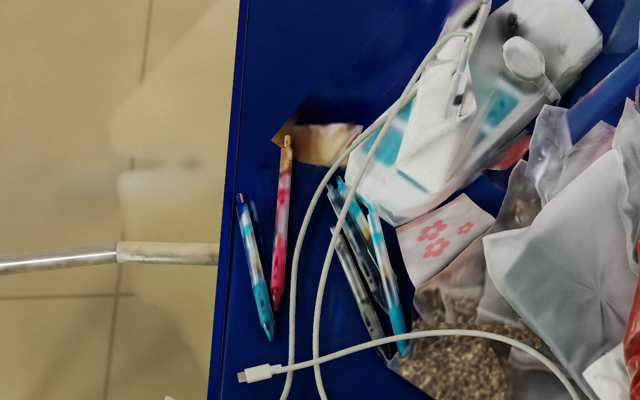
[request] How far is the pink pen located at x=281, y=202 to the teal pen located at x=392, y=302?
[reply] 0.5 feet
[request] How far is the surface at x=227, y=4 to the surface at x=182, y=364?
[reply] 2.0 feet
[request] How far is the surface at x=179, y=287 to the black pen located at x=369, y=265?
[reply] 3.2 feet
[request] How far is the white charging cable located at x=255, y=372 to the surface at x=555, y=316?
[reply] 0.8 feet
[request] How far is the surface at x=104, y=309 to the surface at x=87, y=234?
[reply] 0.4 feet
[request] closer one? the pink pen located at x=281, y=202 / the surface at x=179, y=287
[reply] the pink pen located at x=281, y=202
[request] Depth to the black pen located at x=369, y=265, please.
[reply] 5.3 feet
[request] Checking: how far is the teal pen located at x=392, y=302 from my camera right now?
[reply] 5.2 feet
